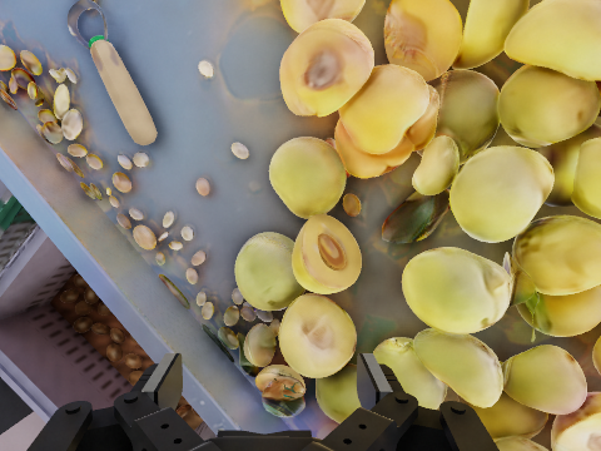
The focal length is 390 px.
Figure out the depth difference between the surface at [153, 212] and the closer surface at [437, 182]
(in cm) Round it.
7 cm, approximately.
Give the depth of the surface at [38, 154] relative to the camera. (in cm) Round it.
It's about 31 cm away.
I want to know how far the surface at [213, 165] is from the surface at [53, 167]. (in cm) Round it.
Just about 13 cm.
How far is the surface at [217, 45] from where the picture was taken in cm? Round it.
Estimated at 31 cm.
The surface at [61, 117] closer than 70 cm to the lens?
Yes
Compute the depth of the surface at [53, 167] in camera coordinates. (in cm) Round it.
About 31 cm from the camera.
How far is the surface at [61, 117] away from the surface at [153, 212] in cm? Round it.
They're about 11 cm apart.
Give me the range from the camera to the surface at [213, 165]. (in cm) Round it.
Somewhere near 31 cm.
